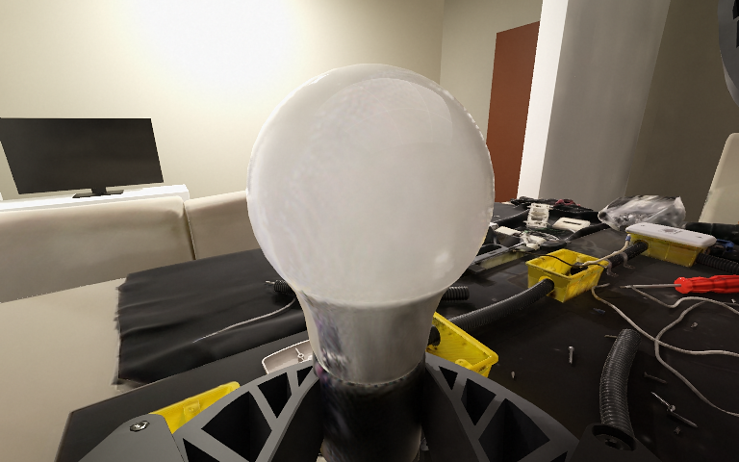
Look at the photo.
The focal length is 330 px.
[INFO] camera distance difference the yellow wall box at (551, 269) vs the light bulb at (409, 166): 42.2 cm
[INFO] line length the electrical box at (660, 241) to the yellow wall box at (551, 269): 30.4 cm
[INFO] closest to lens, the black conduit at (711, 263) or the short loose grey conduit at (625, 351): The short loose grey conduit
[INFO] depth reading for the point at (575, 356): 35.9 cm
